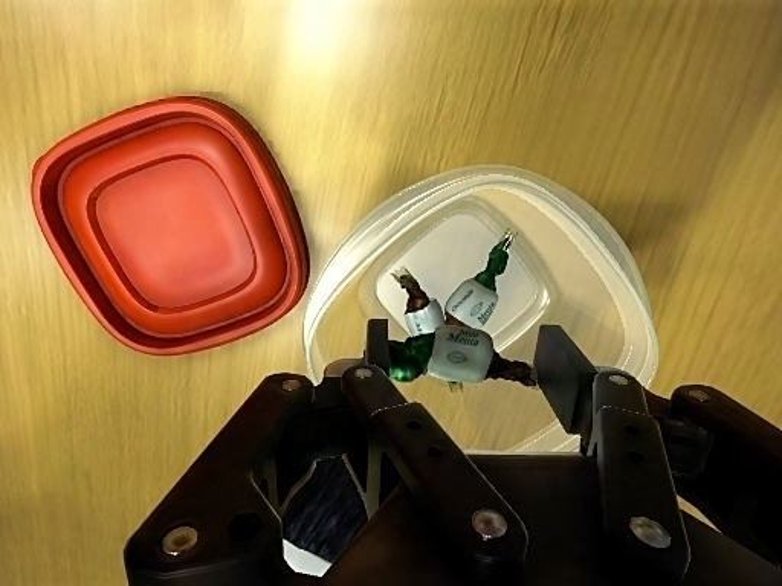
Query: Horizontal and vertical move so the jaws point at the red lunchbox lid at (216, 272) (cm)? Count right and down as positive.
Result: -10.9, -0.9
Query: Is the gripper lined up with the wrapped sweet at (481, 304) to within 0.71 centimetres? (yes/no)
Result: no
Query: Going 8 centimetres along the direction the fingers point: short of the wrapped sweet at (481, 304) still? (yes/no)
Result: no
